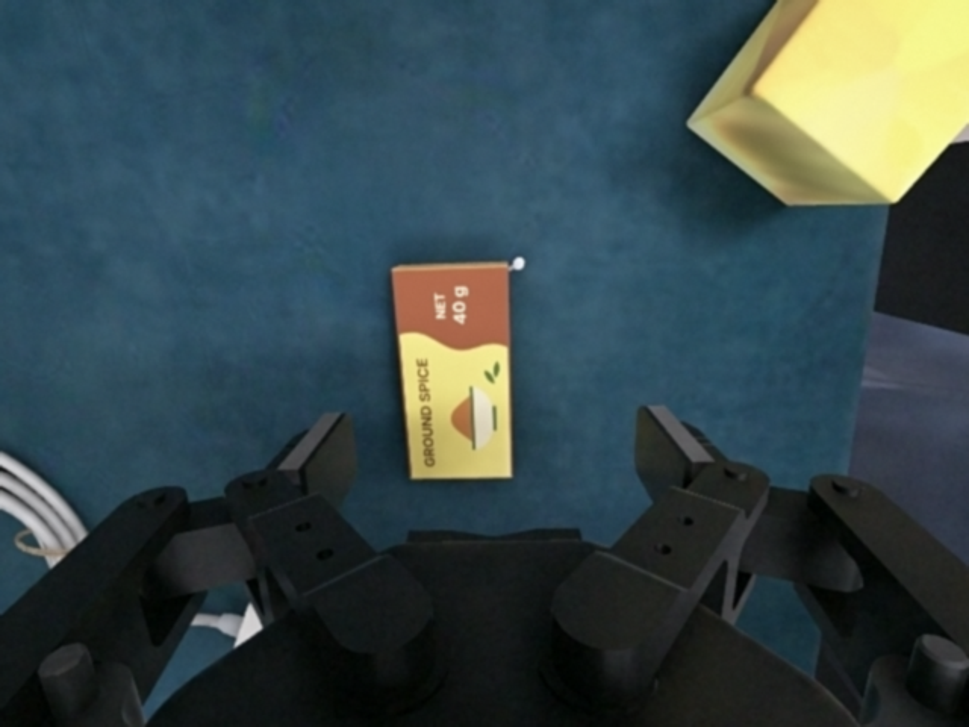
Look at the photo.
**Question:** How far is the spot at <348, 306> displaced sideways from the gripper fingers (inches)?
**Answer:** 3.2 in to the left

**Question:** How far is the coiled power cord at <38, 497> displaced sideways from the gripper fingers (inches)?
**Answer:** 11.2 in to the left

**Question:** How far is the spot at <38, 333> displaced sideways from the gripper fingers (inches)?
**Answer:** 10.5 in to the left

